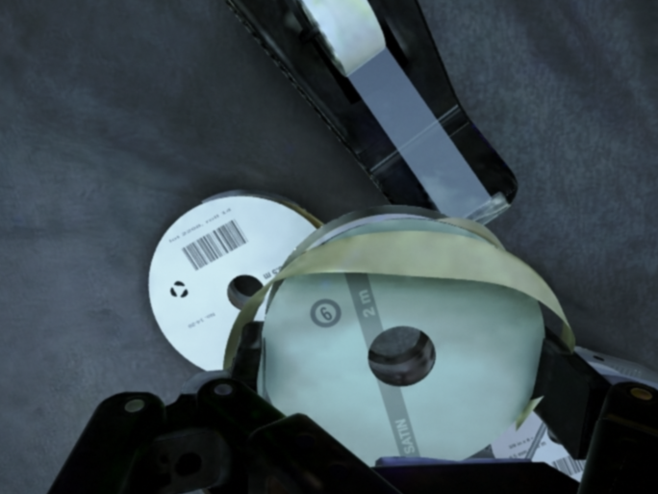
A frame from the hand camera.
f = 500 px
Distance of the ribbon spool @ (309, 373) from the lens in cm?
Answer: approximately 14.8 cm
The spot at (207, 196) from the ribbon spool @ (309, 373), distance in cm?
Answer: approximately 14.0 cm
How far do you reckon the tape roll @ (353, 42) is from the spot at (392, 430) in cm?
Answer: approximately 13.5 cm
Which has the larger depth value, the spot at (218, 191) or the tape roll @ (353, 42)?
Answer: the spot at (218, 191)
the depth at the spot at (95, 131) in cm?
Answer: approximately 24.8 cm
